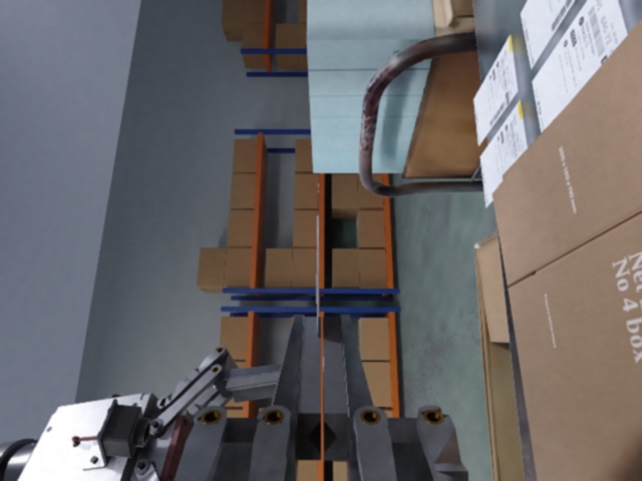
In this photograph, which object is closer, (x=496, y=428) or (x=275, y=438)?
(x=275, y=438)

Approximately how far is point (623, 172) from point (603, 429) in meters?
0.16

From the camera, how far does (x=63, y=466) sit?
0.29 m

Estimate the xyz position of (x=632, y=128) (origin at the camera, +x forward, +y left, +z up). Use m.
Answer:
(0.240, -0.170, 0.061)

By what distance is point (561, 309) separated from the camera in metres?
0.32

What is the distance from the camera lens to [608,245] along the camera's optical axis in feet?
0.86

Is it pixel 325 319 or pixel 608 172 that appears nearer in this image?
pixel 325 319

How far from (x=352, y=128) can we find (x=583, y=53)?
0.62 m

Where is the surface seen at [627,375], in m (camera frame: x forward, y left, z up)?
(0.247, -0.173, -0.076)

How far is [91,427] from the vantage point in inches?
12.32

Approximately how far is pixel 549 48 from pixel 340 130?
0.57 metres

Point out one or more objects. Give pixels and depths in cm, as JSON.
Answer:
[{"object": "white shipping label", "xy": [497, 92], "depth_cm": 55.7}, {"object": "trolley", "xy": [447, 44], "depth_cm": 65.9}]

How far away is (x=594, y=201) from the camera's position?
0.28 meters

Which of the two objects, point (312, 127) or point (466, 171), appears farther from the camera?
point (466, 171)

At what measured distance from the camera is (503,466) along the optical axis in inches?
41.28

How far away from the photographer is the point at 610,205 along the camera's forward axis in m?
0.26

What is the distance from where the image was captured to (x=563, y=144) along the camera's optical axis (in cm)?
30.7

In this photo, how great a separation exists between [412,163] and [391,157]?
5.5 centimetres
